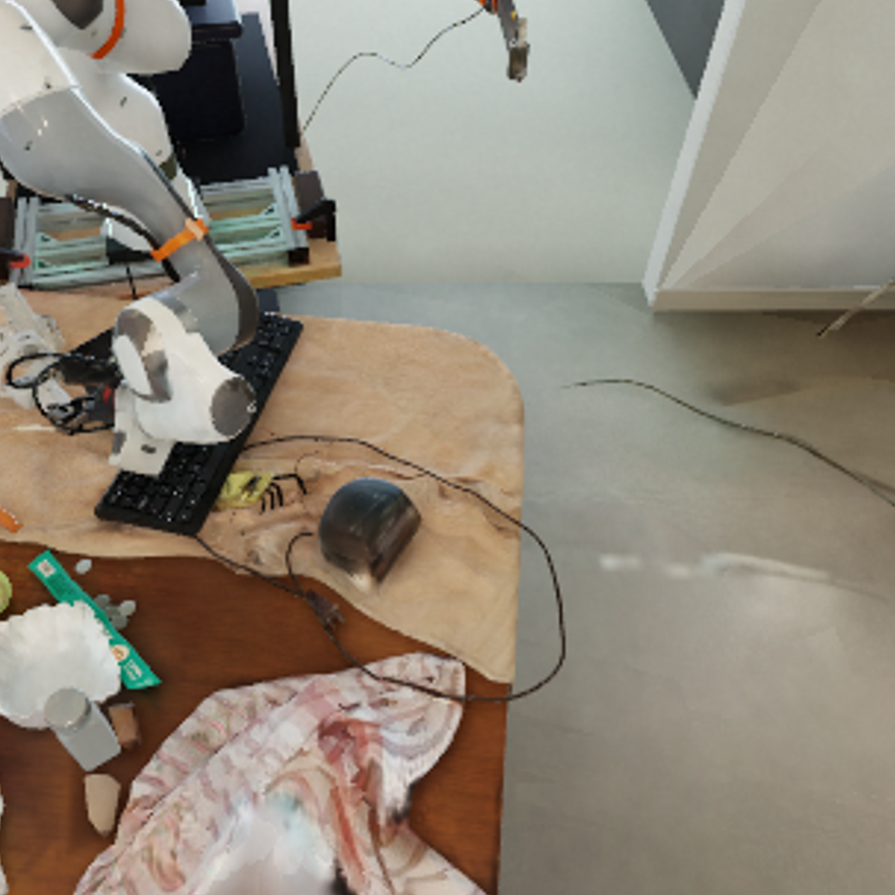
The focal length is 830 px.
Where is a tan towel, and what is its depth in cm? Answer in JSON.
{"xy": [378, 384], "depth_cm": 125.8}
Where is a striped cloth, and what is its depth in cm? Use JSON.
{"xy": [234, 784], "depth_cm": 81.7}
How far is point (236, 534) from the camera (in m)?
1.08
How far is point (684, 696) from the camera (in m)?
1.80
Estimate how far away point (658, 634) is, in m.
1.89
